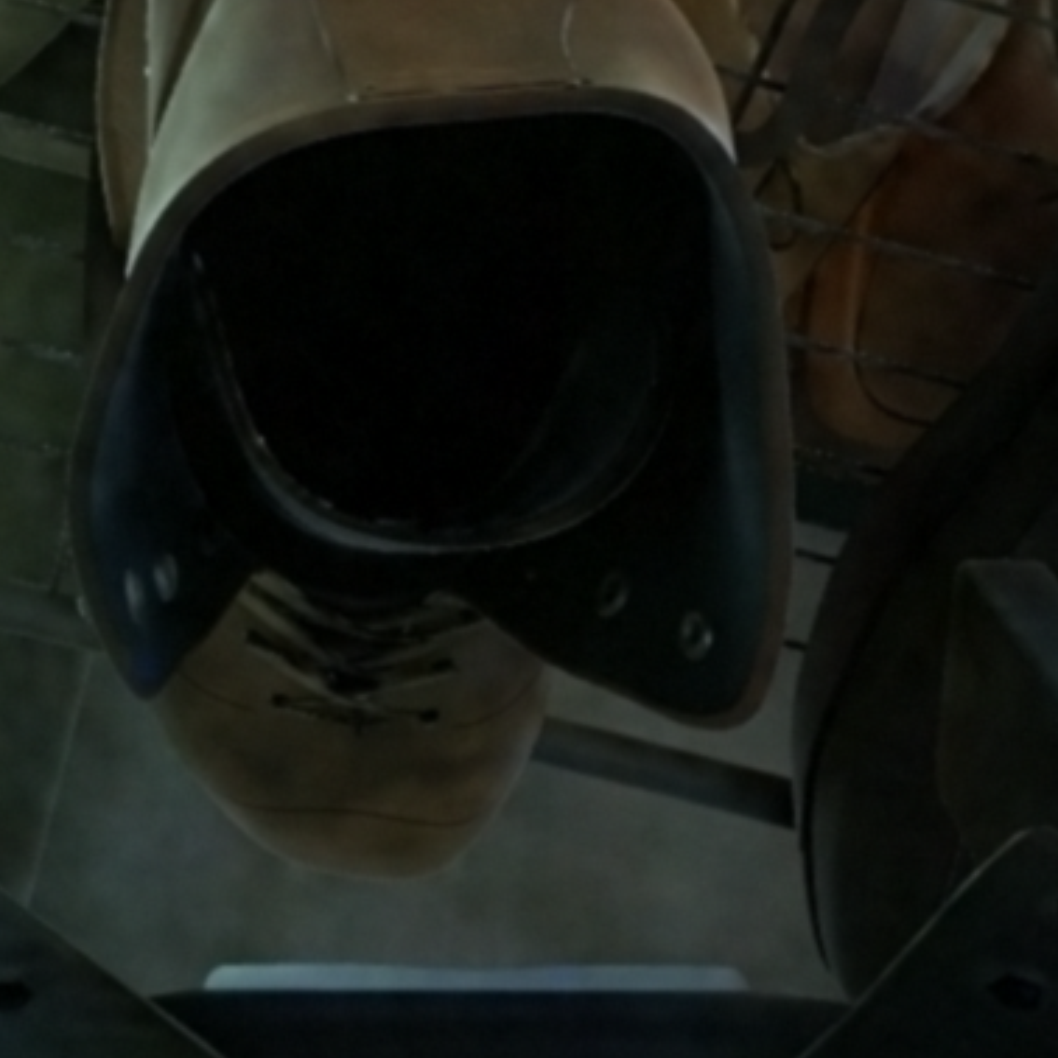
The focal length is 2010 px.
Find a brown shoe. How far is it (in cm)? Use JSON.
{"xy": [474, 443], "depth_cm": 40.1}
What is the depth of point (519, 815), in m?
0.83
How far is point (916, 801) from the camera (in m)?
0.45
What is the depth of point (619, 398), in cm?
27.1
